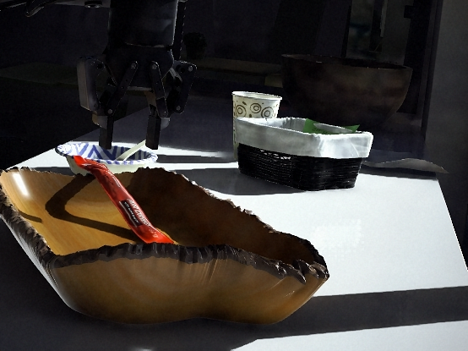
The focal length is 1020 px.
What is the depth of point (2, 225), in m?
1.176
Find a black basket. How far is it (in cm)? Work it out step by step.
Location: (269, 157)
Opposite edges: (234, 140), (360, 166)
Size in the image = √((360 − 234)² + (166 − 140)²) = 129 px
Real size ≈ 20.4 cm
Depth = focal length × real size ÷ size in the image = 1020 × 20.4 ÷ 129 = 161.3 cm
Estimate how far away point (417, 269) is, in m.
1.155
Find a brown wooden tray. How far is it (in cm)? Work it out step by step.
Location: (161, 282)
Opposite edges: (21, 245), (313, 245)
Size in the image = 313 − 21 = 292 px
Real size ≈ 26.3 cm
Depth = focal length × real size ÷ size in the image = 1020 × 26.3 ÷ 292 = 91.9 cm
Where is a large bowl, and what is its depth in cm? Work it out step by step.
Location: (372, 102)
Opposite edges: (282, 84), (403, 100)
Size in the image = √((403 − 282)² + (100 − 84)²) = 122 px
Real size ≈ 28.2 cm
Depth = focal length × real size ÷ size in the image = 1020 × 28.2 ÷ 122 = 235.8 cm
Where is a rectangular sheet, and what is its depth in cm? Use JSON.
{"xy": [417, 163], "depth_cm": 180.3}
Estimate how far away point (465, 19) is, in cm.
234.8
